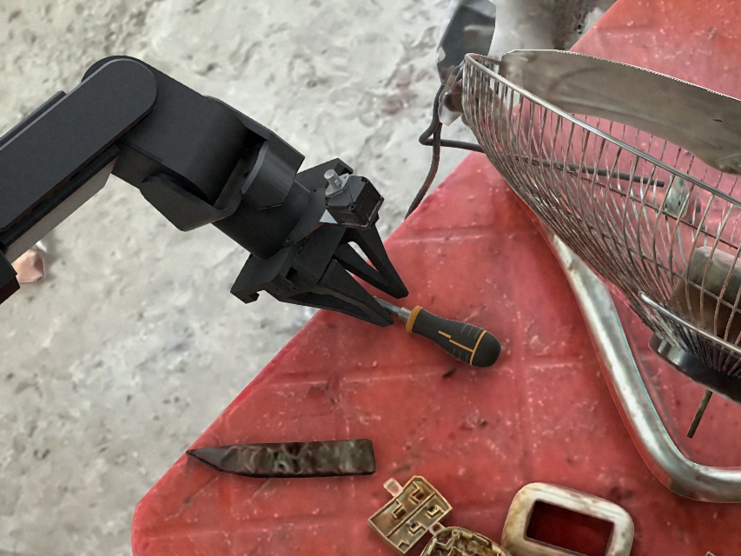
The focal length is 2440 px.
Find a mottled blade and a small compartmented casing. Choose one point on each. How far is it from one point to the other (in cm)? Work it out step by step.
Mottled blade: pixel (234, 458), depth ~ 163.0 cm
Small compartmented casing: pixel (401, 525), depth ~ 161.7 cm
Difference in the image plane ~ 12.0 cm
Depth difference = 163.0 - 161.7 = 1.3 cm
Straight-line distance = sqrt(difference in the image plane**2 + depth difference**2) = sqrt(12.0**2 + 1.3**2) = 12.1 cm
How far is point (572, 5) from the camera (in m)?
2.54
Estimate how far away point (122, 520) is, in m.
2.28
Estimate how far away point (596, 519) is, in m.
1.63
